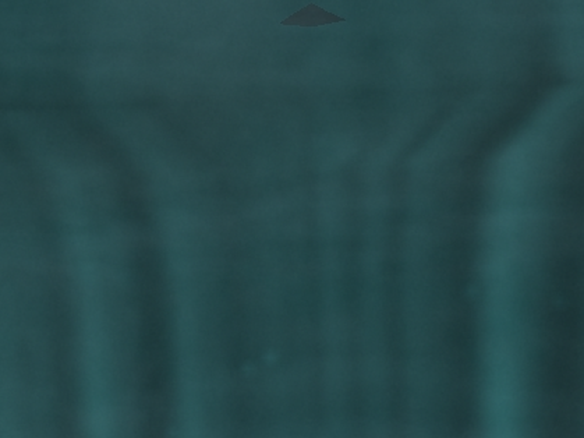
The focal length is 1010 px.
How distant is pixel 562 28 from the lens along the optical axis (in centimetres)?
7.8

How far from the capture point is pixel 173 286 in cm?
7.3

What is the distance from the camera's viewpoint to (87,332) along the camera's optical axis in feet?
0.233

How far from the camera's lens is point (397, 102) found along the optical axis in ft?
0.255

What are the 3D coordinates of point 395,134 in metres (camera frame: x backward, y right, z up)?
(-0.076, 0.008, 0.006)

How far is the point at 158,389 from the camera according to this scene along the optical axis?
2.86 inches

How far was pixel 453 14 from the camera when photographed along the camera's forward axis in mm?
79

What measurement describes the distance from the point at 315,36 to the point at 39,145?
23 millimetres

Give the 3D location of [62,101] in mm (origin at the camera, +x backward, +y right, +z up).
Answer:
(-78, -18, 9)

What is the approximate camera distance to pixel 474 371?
0.072 meters

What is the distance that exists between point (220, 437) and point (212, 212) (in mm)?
16

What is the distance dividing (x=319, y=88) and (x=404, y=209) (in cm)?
1.2

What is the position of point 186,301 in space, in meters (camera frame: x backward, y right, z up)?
(-0.073, -0.008, -0.006)

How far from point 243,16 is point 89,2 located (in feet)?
0.040

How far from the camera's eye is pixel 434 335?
73mm

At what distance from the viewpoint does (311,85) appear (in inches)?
3.10

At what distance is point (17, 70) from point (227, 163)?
1.8 centimetres
